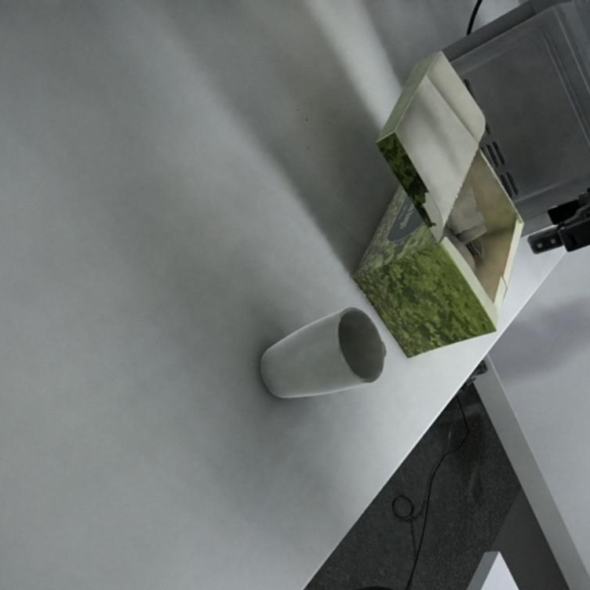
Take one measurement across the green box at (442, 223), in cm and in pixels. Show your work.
Real size ≈ 35.2 cm
Endpoints: (421, 353), (465, 87)
Apparent size = √((465 − 421)² + (353 − 87)²) = 270 px
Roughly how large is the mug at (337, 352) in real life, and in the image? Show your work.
Real size ≈ 11.6 cm
Endpoints: (265, 382), (380, 336)
Apparent size = √((380 − 265)² + (382 − 336)²) = 124 px
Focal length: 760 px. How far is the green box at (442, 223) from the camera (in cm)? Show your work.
Depth = focal length × real size / apparent size = 760 × 35.2 / 270 = 99.1 cm
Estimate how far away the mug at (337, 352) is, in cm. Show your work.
Depth = focal length × real size / apparent size = 760 × 11.6 / 124 = 71.1 cm
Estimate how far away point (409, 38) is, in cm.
124.3
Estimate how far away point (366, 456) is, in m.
0.81
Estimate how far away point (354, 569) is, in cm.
211.4
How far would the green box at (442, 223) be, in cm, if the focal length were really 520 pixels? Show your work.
Depth = focal length × real size / apparent size = 520 × 35.2 / 270 = 67.8 cm
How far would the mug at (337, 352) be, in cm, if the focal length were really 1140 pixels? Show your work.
Depth = focal length × real size / apparent size = 1140 × 11.6 / 124 = 106.6 cm
